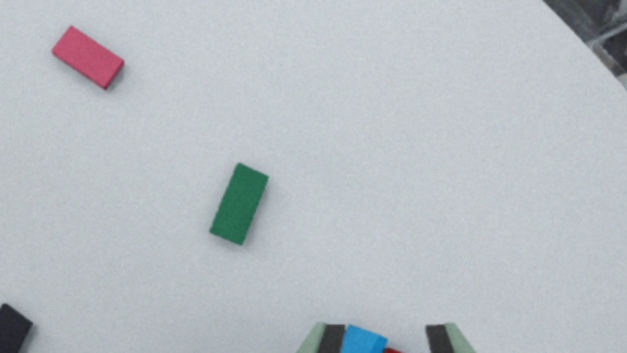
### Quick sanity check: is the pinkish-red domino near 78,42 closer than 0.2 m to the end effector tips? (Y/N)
N

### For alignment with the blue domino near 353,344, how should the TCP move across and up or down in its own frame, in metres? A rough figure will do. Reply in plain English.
The in-plane displacement from the gripper axis to the blue domino near 353,344 amounts to 0.02 m to the left and 0.03 m down.

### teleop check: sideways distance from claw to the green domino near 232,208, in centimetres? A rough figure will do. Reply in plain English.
Compared with the fingertips, the green domino near 232,208 sits off to the side by 9 cm to the left.

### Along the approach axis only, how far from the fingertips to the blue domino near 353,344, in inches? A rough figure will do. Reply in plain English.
The forward distance from the fingertips along the gripper's axis to the blue domino near 353,344 is 3 in.

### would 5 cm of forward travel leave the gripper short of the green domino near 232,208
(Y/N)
Y

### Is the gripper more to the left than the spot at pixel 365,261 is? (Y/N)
N

